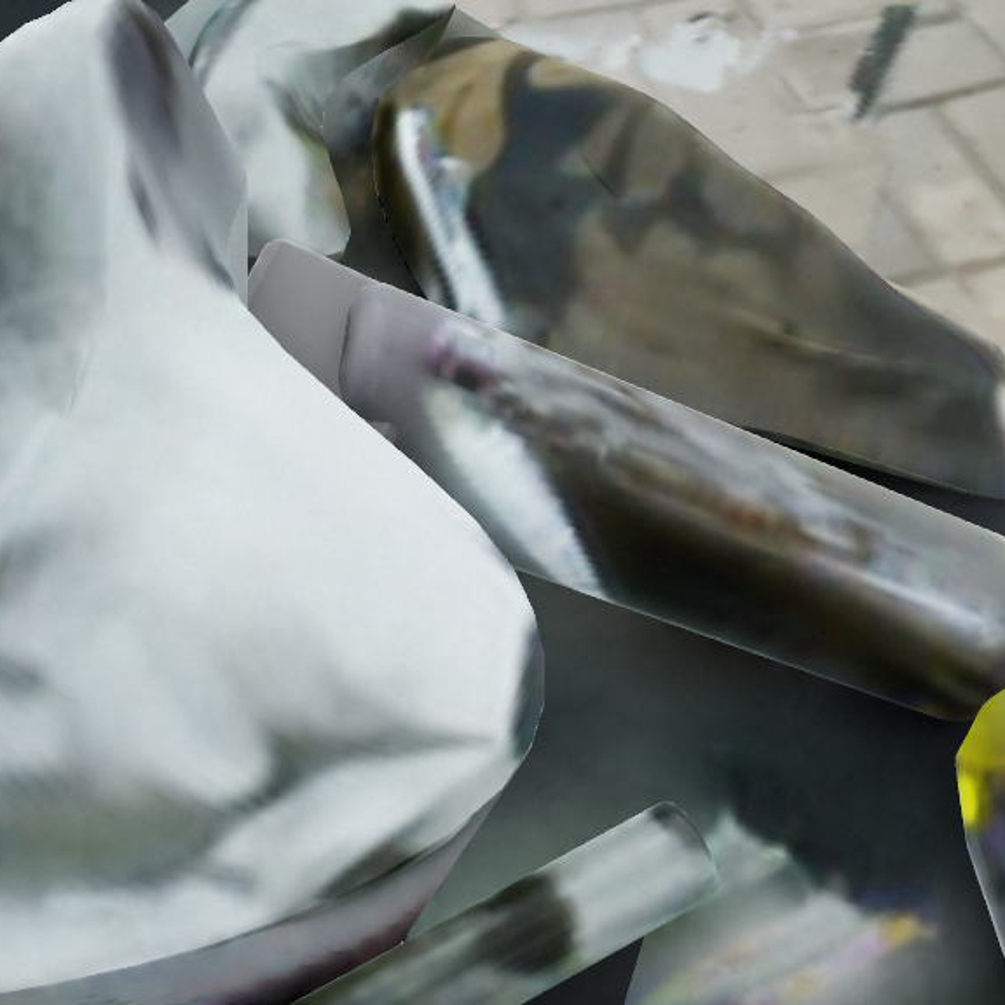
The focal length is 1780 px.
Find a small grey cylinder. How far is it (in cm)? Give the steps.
Position in the image: (660, 854)
Opposite edges: (484, 898), (537, 995)
Size in pixels = √((537 − 484)² + (995 − 898)²) = 111 px
Physical size ≈ 1.1 cm
Distance = focal length × physical size ÷ size in pixels = 1780 × 1.1 ÷ 111 = 17.6 cm
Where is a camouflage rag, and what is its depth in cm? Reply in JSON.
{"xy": [758, 307], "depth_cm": 27.2}
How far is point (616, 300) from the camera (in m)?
0.276
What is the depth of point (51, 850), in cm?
17.0
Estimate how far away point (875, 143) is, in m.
1.591
